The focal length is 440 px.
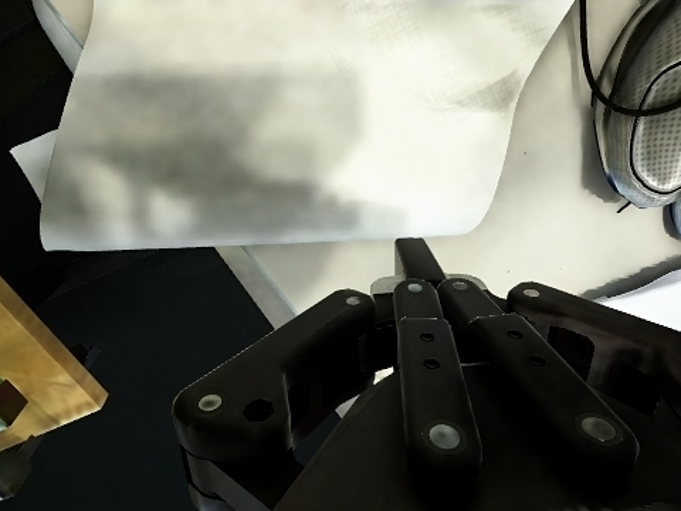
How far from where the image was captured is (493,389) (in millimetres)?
91

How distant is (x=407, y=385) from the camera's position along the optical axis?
83 millimetres

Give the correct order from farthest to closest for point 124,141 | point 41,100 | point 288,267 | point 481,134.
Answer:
point 41,100 → point 288,267 → point 481,134 → point 124,141

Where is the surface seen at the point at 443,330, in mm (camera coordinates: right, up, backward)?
(23, -17, -98)

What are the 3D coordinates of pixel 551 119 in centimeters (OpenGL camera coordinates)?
(15.9, 10.2, -33.4)

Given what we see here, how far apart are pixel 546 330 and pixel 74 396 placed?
0.595 meters

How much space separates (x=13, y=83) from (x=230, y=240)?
1.105m

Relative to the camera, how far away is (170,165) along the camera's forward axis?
0.912 ft

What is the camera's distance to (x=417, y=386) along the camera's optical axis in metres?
0.082

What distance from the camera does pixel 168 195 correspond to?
0.282 m

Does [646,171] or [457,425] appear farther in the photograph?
[646,171]

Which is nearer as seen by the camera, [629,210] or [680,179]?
[680,179]

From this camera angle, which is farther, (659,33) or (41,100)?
(41,100)

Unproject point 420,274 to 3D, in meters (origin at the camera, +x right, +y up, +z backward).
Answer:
(0.025, -0.006, -0.137)

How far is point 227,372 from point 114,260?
123.4cm

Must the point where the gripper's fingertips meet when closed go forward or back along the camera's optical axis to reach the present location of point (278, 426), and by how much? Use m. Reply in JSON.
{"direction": "back", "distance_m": 0.090}

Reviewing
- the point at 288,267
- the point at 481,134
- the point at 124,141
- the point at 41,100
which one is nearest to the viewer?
the point at 124,141

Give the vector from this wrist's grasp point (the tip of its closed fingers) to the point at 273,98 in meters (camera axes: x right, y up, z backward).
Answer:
(-0.069, 0.102, -0.110)

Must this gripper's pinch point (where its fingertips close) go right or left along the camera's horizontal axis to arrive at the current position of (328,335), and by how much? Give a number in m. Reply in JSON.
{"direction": "left", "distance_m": 0.029}

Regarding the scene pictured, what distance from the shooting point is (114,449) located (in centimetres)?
160.1

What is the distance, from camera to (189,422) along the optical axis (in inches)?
3.24

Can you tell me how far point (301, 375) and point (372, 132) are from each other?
225mm

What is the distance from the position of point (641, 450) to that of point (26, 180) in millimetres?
1421

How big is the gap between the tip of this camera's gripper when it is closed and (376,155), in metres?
0.144

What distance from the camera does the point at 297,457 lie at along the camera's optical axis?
1.687 m

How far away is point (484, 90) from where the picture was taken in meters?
0.305
